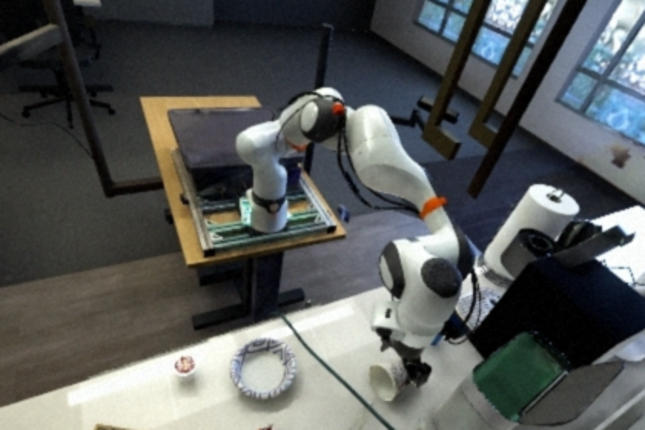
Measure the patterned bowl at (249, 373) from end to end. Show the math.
Real size ≈ 14.8 cm
Edges: (233, 383), (292, 353)
Size in pixels = √((292 − 233)² + (383 − 353)²) = 66 px
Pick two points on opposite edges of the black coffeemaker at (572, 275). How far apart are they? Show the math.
Real size ≈ 31.3 cm
Edges: (563, 355), (580, 218)
Size in pixels = √((580 − 563)² + (355 − 218)²) = 138 px
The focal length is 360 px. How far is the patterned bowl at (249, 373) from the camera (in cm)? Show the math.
Distance from the camera = focal length × real size ÷ size in pixels = 360 × 14.8 ÷ 66 = 80.7 cm
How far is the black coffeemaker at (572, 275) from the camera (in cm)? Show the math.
Distance from the camera = focal length × real size ÷ size in pixels = 360 × 31.3 ÷ 138 = 81.7 cm
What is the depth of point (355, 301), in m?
1.070
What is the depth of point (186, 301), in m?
1.967
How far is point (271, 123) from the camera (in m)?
1.097
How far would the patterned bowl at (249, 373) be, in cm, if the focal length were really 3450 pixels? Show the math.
Distance from the camera = focal length × real size ÷ size in pixels = 3450 × 14.8 ÷ 66 = 773.6 cm
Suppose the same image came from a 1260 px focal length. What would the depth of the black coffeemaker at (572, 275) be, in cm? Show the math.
Distance from the camera = focal length × real size ÷ size in pixels = 1260 × 31.3 ÷ 138 = 285.8 cm
